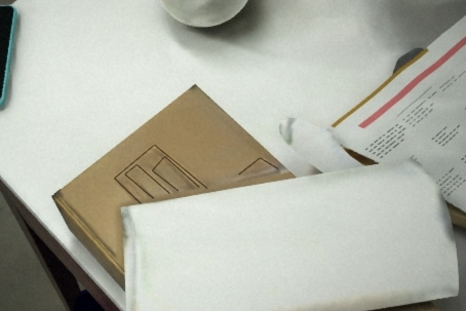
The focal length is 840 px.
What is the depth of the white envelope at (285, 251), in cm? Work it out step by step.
True size ≈ 28.9 cm
Opposite edges: (125, 278), (451, 224)
Apparent size = √((451 − 125)² + (278 − 224)²) = 330 px
Depth = focal length × true size ÷ apparent size = 840 × 28.9 ÷ 330 = 73.6 cm
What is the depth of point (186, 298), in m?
0.723
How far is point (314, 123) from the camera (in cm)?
89.6
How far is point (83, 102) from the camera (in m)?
0.941
